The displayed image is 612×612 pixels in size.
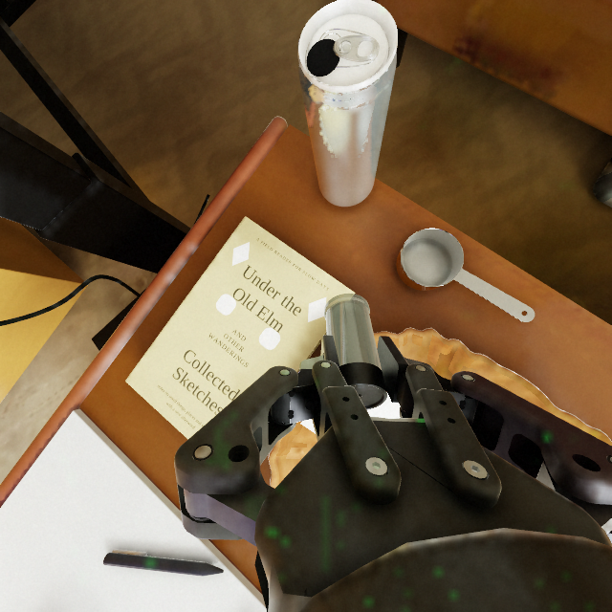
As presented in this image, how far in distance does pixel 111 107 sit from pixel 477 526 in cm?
128.4

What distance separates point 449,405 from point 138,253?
0.56m

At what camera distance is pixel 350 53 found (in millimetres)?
153

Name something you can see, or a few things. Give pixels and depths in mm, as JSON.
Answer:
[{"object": "silver can", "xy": [347, 122], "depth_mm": 171}, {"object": "pen", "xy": [111, 557], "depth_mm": 280}]

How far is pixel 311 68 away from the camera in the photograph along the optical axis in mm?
156

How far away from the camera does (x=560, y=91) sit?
1.778 feet

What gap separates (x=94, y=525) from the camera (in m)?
0.29

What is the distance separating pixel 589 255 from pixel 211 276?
0.87 m

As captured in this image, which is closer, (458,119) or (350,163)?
(350,163)

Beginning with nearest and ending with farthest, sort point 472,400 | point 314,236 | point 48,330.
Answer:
point 472,400, point 314,236, point 48,330

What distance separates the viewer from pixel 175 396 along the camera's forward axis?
10.62 inches

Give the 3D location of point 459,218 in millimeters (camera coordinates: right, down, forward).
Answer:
(397, -226, 714)

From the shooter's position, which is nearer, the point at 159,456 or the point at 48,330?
the point at 159,456

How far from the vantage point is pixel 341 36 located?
0.15m

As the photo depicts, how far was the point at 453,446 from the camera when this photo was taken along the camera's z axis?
7.8 centimetres

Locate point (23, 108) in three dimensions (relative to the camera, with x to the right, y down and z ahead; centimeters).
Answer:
(-97.7, -68.3, 95.5)

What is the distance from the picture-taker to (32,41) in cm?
97.8

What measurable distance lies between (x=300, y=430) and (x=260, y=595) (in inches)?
7.20
